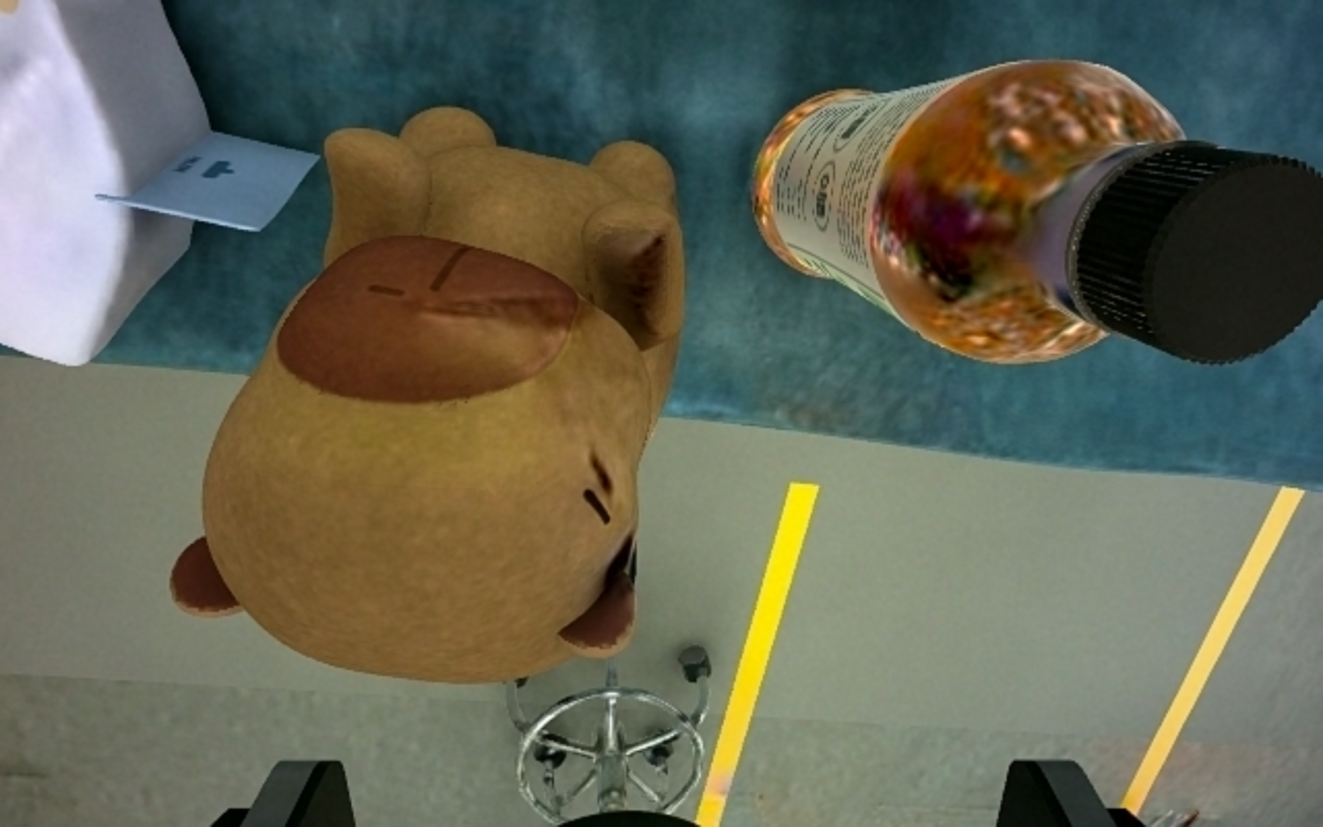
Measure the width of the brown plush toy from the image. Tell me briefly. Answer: Roughly 8.7 centimetres.
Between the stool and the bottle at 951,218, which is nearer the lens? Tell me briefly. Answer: Looks like the bottle.
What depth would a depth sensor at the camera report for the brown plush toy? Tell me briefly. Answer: 15.3 centimetres from the camera.
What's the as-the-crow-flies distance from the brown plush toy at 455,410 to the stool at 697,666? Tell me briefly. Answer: Somewhere around 117.7 centimetres.
